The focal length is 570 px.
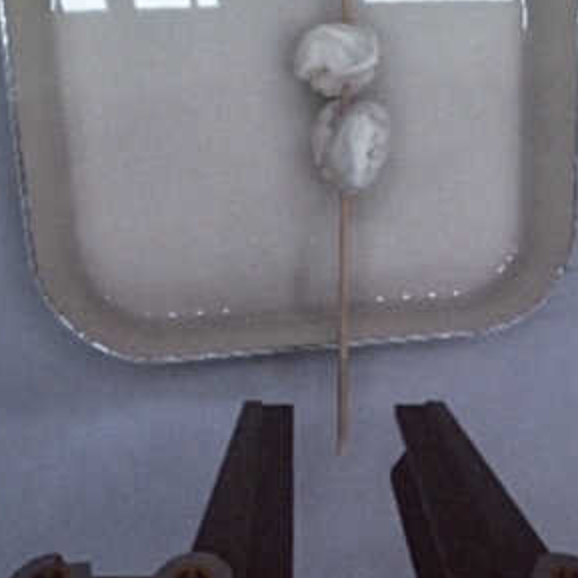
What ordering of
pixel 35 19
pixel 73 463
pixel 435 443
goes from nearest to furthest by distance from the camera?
1. pixel 435 443
2. pixel 35 19
3. pixel 73 463

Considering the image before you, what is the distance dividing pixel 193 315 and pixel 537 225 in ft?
0.355

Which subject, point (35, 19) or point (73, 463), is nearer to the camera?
point (35, 19)

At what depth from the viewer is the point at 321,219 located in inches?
6.67

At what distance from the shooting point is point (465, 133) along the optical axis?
0.174 metres

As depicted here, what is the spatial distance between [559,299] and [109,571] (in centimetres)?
16.9

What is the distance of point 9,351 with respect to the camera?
0.534 ft

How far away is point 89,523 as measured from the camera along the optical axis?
172mm

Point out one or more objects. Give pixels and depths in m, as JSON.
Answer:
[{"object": "tan wooden skewer", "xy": [341, 441], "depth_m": 0.157}]

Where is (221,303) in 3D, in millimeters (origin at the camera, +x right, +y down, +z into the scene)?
(-20, 4, 168)

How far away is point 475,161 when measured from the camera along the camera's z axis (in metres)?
0.175

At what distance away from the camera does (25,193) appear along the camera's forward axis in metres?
0.141

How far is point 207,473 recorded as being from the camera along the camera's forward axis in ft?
0.578

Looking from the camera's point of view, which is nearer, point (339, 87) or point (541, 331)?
point (339, 87)

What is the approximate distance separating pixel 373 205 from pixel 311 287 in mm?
31

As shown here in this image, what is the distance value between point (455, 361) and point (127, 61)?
0.133 meters

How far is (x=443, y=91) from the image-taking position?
0.560 feet

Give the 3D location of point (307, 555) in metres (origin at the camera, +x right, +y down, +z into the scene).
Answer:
(0.006, 0.088, 0.185)
